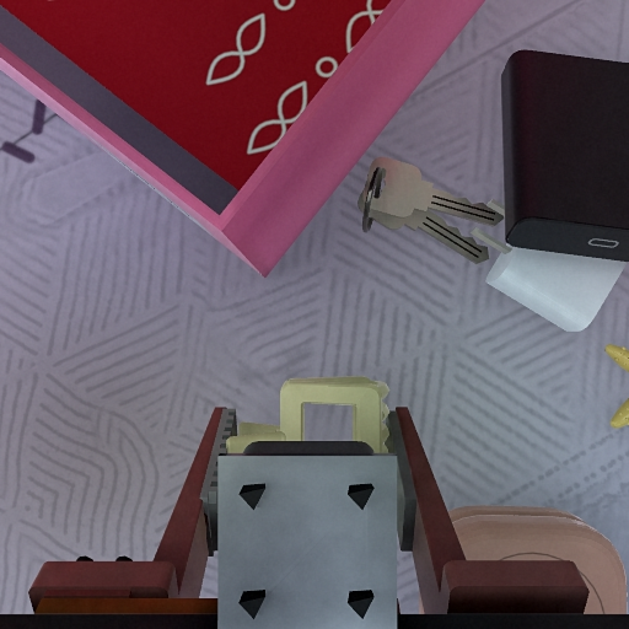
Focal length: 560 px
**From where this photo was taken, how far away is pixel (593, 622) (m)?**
0.097 m

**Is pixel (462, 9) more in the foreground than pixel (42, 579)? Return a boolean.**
false

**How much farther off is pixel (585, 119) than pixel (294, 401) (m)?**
0.029 m

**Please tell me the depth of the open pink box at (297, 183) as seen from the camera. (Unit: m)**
0.155 m

